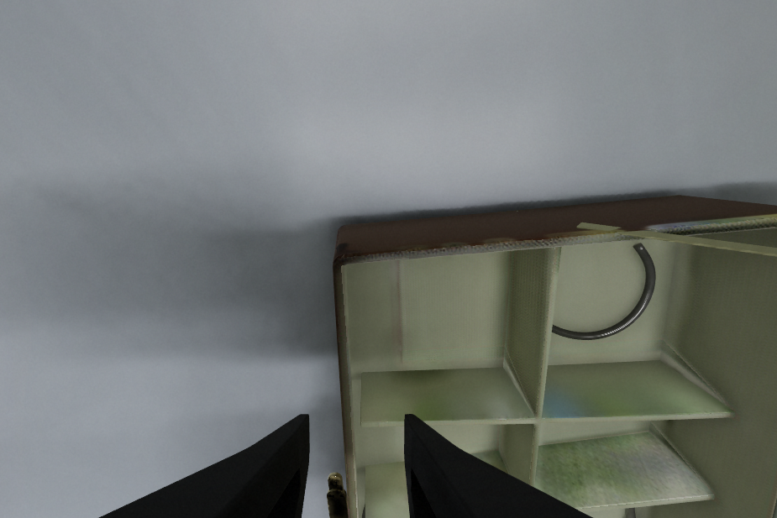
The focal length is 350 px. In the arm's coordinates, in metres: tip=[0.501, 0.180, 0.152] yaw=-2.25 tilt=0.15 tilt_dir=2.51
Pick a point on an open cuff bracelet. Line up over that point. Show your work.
Open cuff bracelet: pixel (595, 336)
Going straight down, the gripper lands at: (359, 312)
Offset right in the picture ≈ 0.122 m
Offset up in the picture ≈ -0.012 m
Picture right, in the arm's axes = (cos(yaw), sin(yaw)) = (cos(-2.25), sin(-2.25)) = (-0.628, -0.778)
Picture up, in the arm's axes = (-sin(yaw), cos(yaw)) = (0.778, -0.628)
Move = offset right × picture right + offset up × picture up = 0.122 × (-0.628, -0.778) + (-0.012) × (0.778, -0.628) = (-0.086, -0.087) m
Goal = tip + move = (0.501, 0.180) + (-0.086, -0.087) = (0.415, 0.093) m
Distance to move = √((-0.086)² + (-0.087)²) = 0.122 m
Lined up already (within 0.02 m)? 0.122 ≥ 0.02, so no
